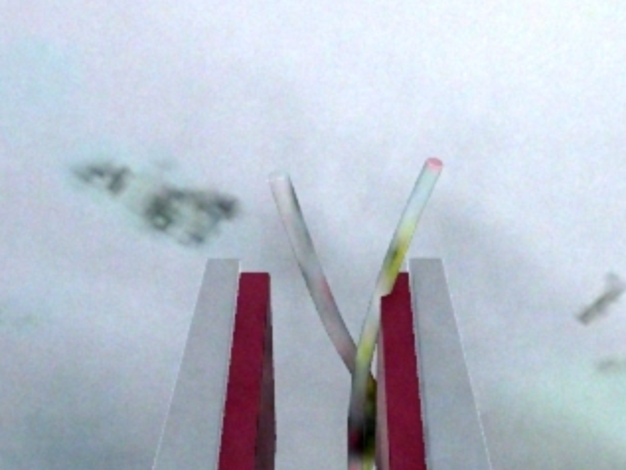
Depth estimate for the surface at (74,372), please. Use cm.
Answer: 15.6
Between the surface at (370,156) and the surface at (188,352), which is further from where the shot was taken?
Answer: surface at (370,156)
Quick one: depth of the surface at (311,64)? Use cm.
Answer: 13.1
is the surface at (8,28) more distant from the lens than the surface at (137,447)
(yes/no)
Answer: no
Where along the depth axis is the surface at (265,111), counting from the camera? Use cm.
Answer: 13.4
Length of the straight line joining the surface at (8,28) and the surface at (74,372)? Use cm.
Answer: 4.9
